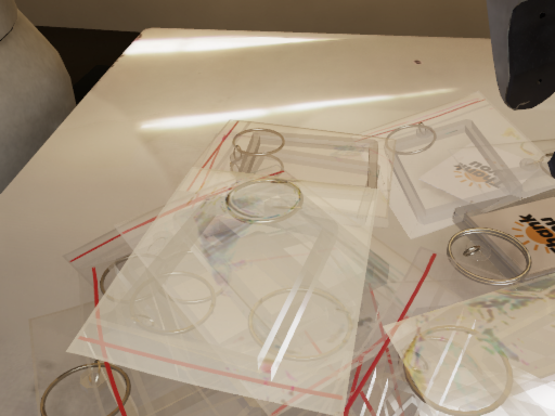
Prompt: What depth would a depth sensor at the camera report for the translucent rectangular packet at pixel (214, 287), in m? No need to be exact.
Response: 0.15 m

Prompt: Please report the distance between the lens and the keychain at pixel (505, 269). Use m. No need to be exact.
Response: 0.20 m

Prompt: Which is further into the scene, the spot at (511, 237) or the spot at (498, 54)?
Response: the spot at (511, 237)

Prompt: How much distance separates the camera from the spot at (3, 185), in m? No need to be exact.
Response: 0.41 m

